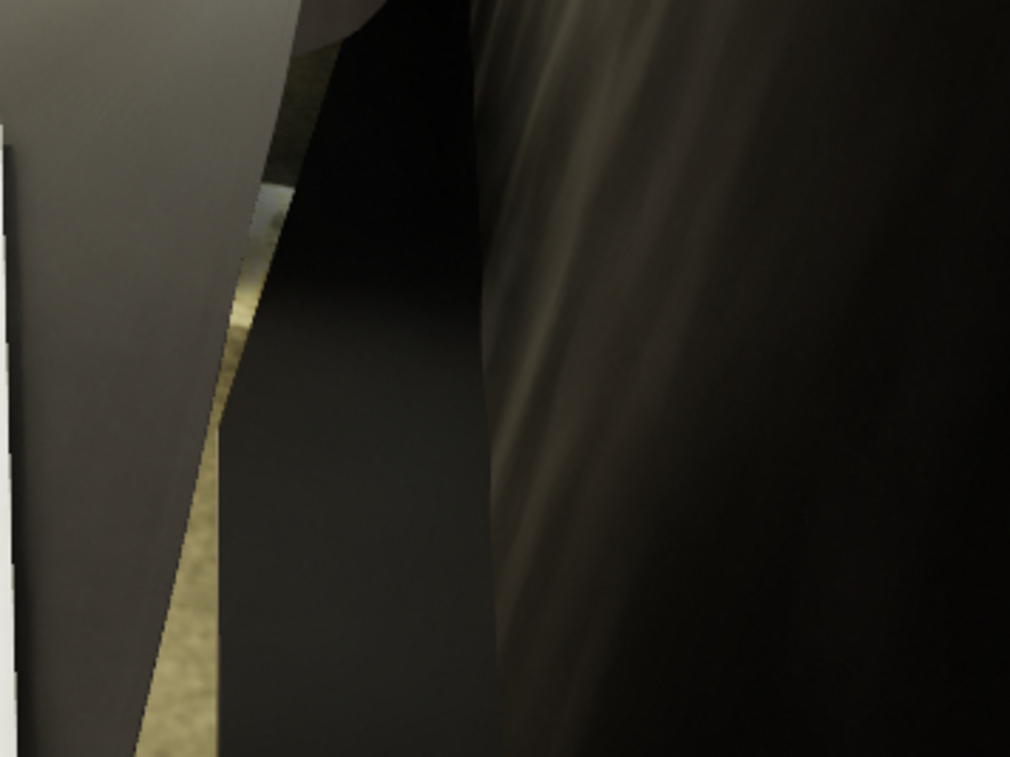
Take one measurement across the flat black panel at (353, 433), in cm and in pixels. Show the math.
Physical size ≈ 34.0 cm
Opposite edges: (215, 433), (487, 433)
Size in the image = 487 − 215 = 272 px
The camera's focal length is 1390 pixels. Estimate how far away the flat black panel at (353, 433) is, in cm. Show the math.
Distance = focal length × physical size ÷ size in the image = 1390 × 34.0 ÷ 272 = 173.8 cm
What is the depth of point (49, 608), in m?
0.285
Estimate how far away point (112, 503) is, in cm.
31.3
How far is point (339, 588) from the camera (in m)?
1.437
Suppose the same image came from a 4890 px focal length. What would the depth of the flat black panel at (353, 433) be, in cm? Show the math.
Distance = focal length × physical size ÷ size in the image = 4890 × 34.0 ÷ 272 = 611.2 cm
